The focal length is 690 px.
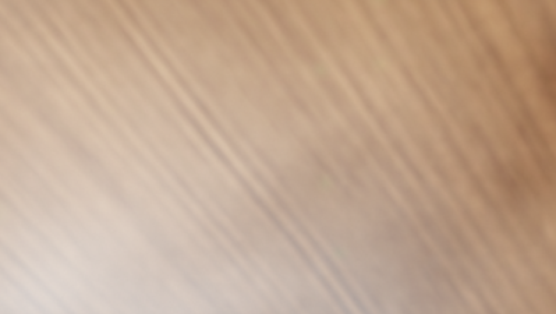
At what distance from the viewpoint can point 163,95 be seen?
70 millimetres

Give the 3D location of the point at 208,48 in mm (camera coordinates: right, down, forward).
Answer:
(-7, -11, 68)

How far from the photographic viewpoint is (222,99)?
7.0cm

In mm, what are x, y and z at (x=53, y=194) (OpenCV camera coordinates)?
(-24, 4, 75)

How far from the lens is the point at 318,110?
7.1 cm

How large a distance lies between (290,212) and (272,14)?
0.022 metres

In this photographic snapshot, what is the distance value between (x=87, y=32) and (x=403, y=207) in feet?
0.124

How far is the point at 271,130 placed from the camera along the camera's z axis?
7.2 centimetres

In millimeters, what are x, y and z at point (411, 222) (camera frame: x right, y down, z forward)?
(15, 7, 77)

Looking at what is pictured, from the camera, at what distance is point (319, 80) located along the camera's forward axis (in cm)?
6.9

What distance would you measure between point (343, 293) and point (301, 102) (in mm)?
25

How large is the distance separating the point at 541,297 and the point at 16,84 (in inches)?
2.49

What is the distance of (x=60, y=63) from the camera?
0.225 feet

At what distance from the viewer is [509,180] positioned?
74mm

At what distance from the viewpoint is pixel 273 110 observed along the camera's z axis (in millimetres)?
71

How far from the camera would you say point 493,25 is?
6.7 cm
